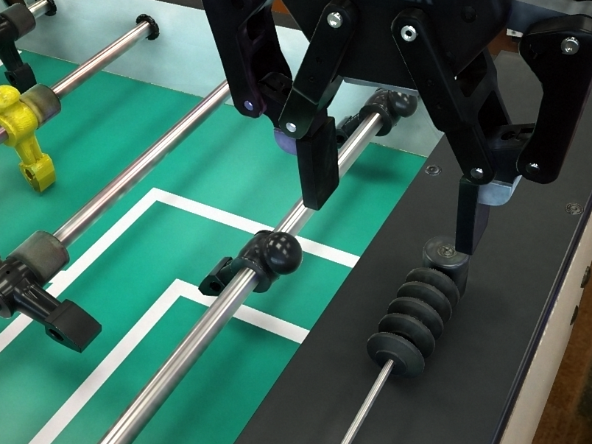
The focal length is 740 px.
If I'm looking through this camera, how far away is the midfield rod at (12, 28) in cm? 81
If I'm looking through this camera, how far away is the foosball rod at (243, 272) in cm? 51
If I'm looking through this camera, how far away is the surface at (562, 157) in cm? 24
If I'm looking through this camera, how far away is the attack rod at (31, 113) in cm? 67
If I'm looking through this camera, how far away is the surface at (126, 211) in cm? 69
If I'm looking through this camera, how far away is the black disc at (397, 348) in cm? 37
